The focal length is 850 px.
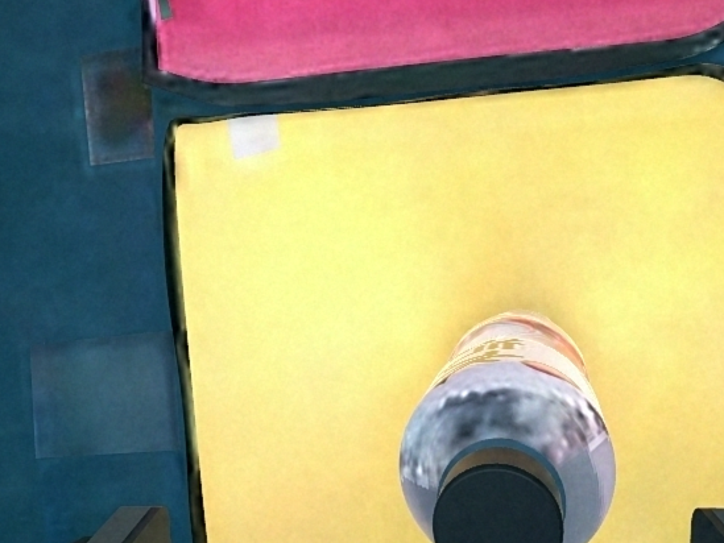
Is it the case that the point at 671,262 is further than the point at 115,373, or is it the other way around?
the point at 115,373

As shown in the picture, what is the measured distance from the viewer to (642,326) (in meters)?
0.401

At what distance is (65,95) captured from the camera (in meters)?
0.420

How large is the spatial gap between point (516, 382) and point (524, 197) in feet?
0.597

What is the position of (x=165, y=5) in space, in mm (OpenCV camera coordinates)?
(-93, -126, 411)

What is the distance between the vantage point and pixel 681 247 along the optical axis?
0.398 metres

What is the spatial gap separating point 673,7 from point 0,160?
1.084ft

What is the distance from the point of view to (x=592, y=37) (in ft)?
1.302

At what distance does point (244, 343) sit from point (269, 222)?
6.0 cm

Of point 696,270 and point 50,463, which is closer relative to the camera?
point 696,270

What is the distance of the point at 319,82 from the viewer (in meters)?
0.407

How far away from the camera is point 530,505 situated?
0.196m

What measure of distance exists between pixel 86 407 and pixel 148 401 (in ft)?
0.102

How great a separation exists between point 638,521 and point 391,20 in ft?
0.879

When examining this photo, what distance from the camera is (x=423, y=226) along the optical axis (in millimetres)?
407

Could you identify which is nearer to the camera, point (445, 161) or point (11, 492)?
point (445, 161)

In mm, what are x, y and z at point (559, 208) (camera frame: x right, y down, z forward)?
(94, -30, 402)

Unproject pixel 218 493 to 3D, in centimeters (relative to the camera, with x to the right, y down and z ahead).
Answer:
(-7.0, 10.9, 42.0)

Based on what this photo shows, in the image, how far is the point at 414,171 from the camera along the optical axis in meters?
0.406

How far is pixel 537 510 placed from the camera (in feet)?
0.643

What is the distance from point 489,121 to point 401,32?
60mm
